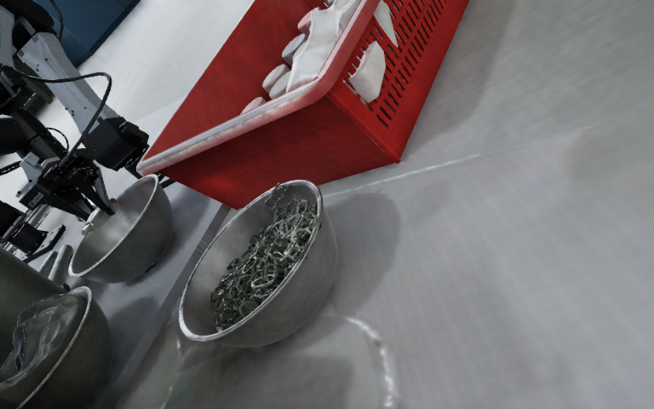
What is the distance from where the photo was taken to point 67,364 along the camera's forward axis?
2.525 feet

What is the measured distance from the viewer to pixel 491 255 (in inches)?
20.91

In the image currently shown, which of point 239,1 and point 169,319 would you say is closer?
point 169,319

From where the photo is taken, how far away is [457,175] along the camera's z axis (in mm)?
637

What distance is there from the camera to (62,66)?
115.8cm

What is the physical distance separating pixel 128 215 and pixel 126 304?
0.615 ft

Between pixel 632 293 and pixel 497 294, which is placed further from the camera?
pixel 497 294

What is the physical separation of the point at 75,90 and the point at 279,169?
0.538 meters

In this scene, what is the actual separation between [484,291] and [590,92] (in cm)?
21.4

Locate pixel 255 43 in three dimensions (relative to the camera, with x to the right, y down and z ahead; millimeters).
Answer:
(-116, -261, 1057)

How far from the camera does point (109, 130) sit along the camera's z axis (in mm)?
1149

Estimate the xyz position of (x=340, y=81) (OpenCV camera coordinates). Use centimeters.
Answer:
(1.3, -12.4, 65.6)

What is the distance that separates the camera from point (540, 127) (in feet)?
1.960

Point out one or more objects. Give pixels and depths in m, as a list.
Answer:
- steel bowl [129,248]: 0.934 m

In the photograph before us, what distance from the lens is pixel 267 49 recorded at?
41.92 inches

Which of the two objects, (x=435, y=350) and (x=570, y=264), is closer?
(x=570, y=264)

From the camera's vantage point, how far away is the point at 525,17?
2.456 ft

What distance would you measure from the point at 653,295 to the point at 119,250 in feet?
2.362
